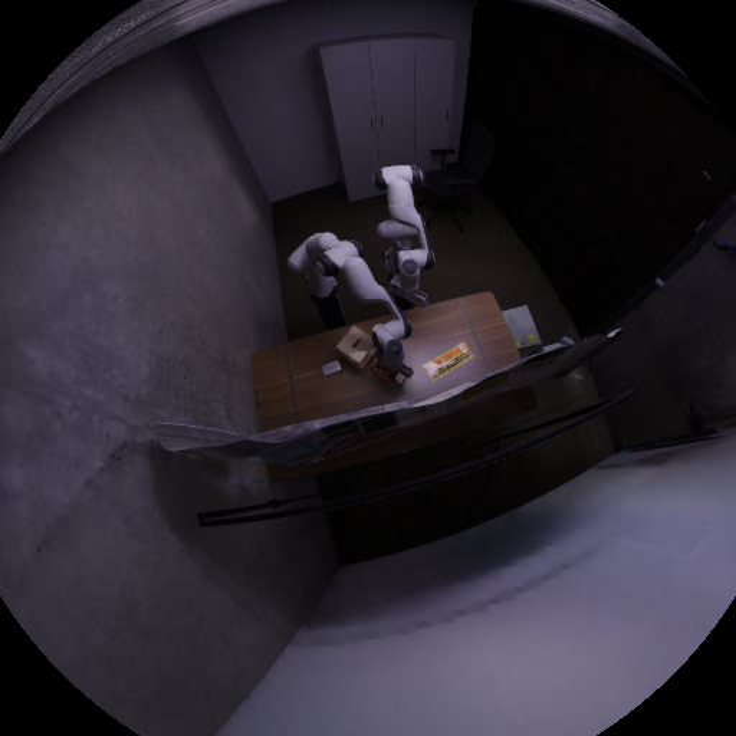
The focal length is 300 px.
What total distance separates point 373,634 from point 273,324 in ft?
7.205

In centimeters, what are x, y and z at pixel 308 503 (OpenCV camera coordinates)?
(-40.4, 92.1, 185.3)

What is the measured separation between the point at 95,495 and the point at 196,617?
1.526 feet

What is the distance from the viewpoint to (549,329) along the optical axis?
8.009 ft

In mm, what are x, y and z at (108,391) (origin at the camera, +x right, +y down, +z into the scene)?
(-691, 63, 582)

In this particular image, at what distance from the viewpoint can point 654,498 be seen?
92.5 centimetres

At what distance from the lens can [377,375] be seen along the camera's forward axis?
1.545 m

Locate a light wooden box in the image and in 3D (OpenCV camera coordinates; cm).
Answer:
(362, 344), at (-2.5, -11.9, 148.8)

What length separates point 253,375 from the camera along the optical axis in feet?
5.284

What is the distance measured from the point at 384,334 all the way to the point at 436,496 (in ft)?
4.880

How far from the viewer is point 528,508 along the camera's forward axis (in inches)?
73.82

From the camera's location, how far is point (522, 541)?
1.369 m

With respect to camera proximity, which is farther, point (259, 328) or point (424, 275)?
point (424, 275)

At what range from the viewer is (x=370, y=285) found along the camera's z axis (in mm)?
1148

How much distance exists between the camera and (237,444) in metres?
0.667

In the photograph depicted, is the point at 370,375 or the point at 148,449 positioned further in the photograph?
the point at 370,375

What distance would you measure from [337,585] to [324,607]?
0.317 metres

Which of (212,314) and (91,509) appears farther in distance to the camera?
(212,314)
